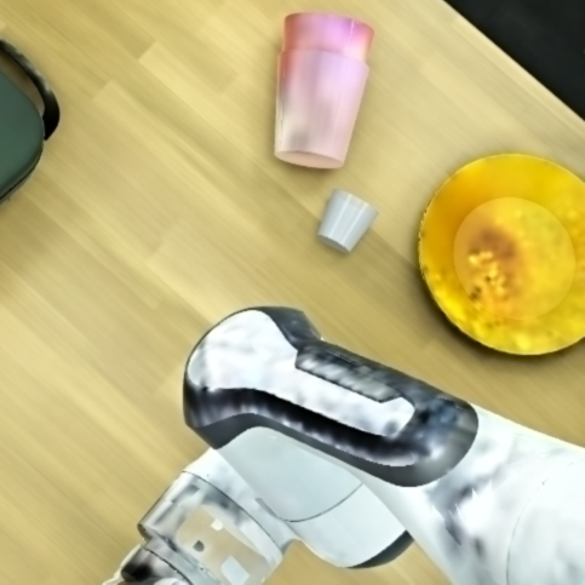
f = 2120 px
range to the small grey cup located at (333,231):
1.72 m
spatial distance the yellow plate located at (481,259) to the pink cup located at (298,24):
0.25 m
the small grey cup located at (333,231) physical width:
0.04 m
